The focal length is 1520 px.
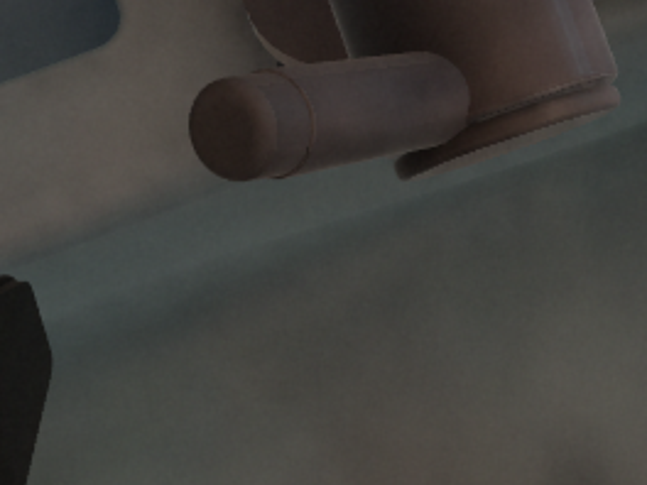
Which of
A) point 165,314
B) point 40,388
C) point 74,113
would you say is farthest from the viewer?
point 165,314

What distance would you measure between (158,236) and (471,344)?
6.2 centimetres

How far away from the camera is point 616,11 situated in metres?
0.198

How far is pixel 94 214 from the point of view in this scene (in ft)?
0.668

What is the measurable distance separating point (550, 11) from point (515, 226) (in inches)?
4.21

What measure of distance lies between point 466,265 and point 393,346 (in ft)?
0.059

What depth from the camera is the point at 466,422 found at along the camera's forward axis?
252 millimetres

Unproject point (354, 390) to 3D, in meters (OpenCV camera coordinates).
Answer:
(0.005, 0.024, 0.254)

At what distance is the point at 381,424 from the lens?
25.3 cm

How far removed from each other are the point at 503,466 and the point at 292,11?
0.316ft

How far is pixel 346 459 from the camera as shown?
254 mm

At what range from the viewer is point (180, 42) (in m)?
0.201

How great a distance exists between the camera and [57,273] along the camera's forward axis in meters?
0.217

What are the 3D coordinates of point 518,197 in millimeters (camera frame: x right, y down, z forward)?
(32, -7, 251)

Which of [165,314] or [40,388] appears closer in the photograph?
[40,388]

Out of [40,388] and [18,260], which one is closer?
[40,388]

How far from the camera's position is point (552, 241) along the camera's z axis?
25.2 cm

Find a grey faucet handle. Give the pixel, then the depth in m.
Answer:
(302, 128), 0.126 m
